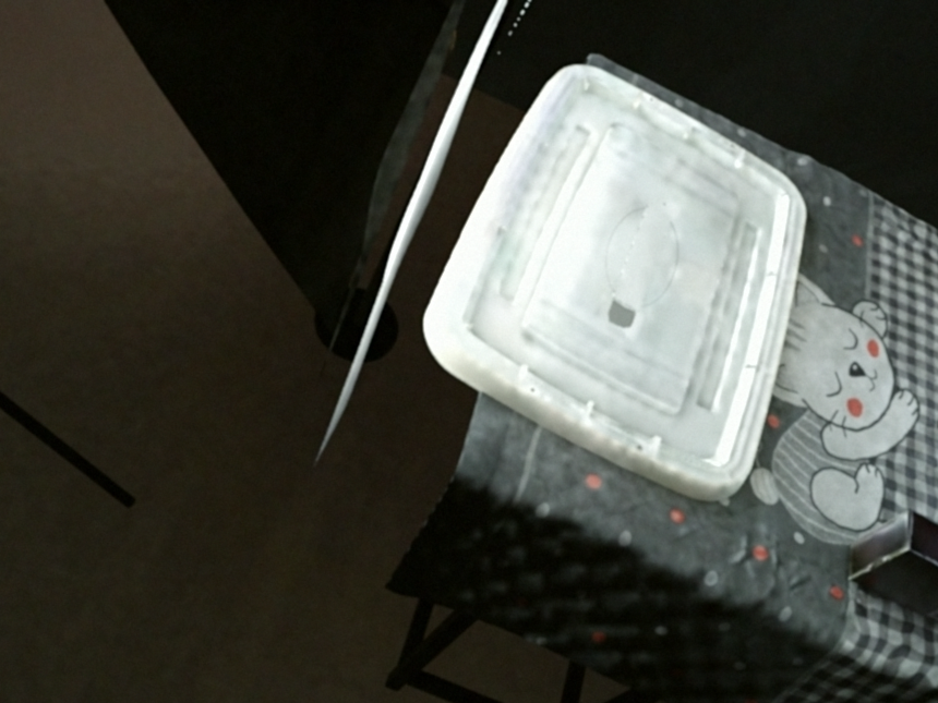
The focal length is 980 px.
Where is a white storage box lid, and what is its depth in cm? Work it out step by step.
Pixel: (653, 361)
Edges: (477, 201), (780, 353)
Size in the image = √((780 − 477)² + (353 − 201)²) = 339 px
Physical size ≈ 27.7 cm
Distance = focal length × physical size ÷ size in the image = 980 × 27.7 ÷ 339 = 80.1 cm
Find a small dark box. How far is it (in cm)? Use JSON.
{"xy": [926, 562], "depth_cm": 68.9}
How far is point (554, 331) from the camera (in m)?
0.735
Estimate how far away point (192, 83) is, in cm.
64.6
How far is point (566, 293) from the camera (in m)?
0.759
